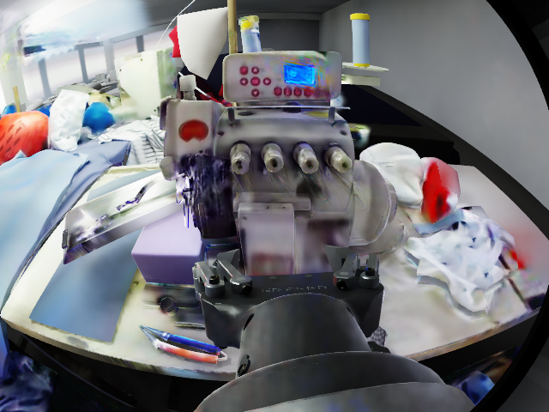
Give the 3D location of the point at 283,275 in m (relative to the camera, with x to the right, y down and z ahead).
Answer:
(0.005, 0.040, 0.142)

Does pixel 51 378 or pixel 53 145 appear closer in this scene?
pixel 51 378

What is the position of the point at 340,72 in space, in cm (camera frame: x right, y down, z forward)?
(9.5, -19.4, 33.2)

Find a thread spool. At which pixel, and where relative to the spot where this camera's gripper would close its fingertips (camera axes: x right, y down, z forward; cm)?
[252, 39], offset (-5.7, -41.9, 26.3)

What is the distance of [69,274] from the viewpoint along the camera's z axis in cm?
36.4

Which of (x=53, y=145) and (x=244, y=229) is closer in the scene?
(x=244, y=229)

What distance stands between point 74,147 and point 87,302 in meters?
0.887

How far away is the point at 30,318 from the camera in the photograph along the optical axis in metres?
0.269

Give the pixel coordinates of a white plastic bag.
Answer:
(68, 101)

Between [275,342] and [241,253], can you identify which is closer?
[275,342]

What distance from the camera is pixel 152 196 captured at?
1.287 feet

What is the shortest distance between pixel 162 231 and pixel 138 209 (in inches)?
2.37

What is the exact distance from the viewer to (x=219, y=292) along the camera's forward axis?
0.115 metres

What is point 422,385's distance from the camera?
0.030 meters

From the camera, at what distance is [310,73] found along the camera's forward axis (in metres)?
0.333

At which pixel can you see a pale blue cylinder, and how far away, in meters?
(362,44), 0.512 meters

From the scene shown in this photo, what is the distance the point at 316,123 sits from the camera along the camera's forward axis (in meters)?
0.307

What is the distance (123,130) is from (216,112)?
0.870 metres

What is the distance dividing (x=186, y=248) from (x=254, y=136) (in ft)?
0.553

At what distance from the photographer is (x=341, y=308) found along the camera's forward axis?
87 mm

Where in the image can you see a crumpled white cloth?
(467,275)
